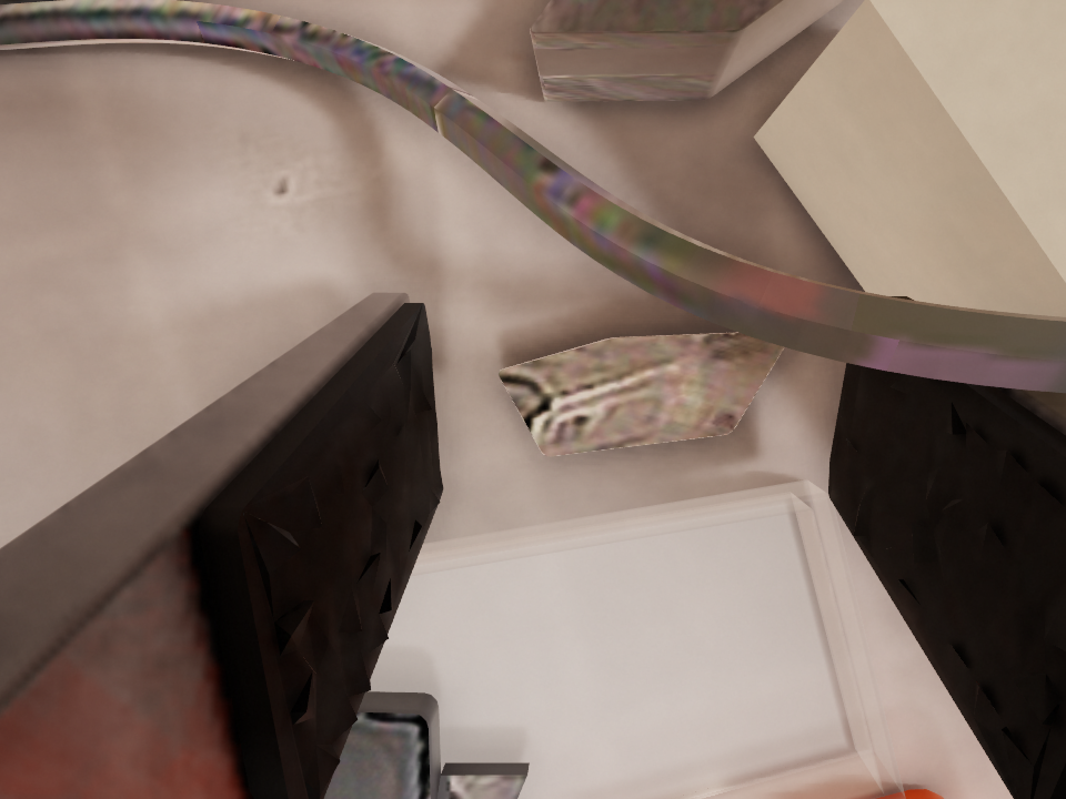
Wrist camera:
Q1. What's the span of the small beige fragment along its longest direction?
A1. 3.4 centimeters

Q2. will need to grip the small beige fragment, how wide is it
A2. 1.5 centimeters

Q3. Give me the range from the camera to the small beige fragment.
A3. 9.4 centimeters

